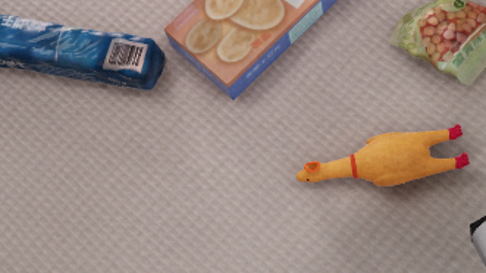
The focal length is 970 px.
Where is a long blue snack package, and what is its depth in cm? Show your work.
Location: (66, 52)
Endpoints: (57, 76), (65, 26)
Size in the image = √((65 − 57)² + (76 − 26)²) = 51 px
Physical size ≈ 5.2 cm
Distance = focal length × physical size ÷ size in the image = 970 × 5.2 ÷ 51 = 98.9 cm
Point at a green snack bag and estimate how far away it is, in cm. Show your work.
Location: (463, 30)
Endpoints: (433, 66), (470, 0)
Size in the image = √((470 − 433)² + (66 − 0)²) = 76 px
Physical size ≈ 7.7 cm
Distance = focal length × physical size ÷ size in the image = 970 × 7.7 ÷ 76 = 98.3 cm
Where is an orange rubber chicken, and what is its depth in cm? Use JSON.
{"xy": [372, 160], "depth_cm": 89.2}
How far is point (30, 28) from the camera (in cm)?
100.1
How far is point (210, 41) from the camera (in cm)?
96.3
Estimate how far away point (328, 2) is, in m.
0.977
